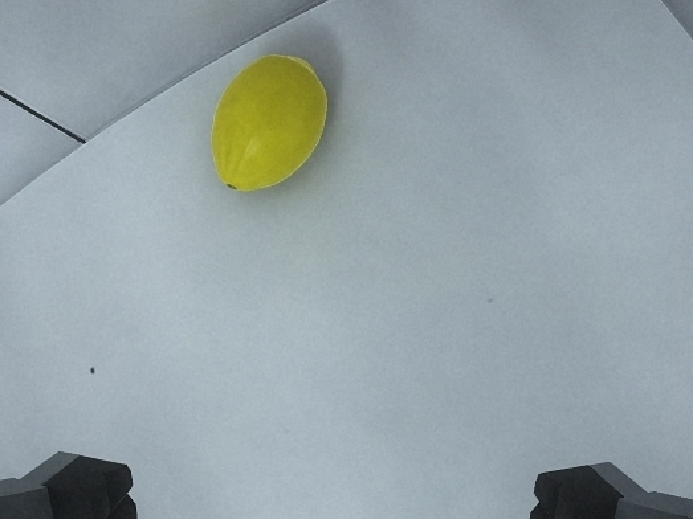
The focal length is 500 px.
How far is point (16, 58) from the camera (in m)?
0.24
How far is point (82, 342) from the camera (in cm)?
31.3
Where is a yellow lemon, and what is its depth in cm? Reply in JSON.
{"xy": [270, 143], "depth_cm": 26.0}
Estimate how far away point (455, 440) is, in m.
0.27
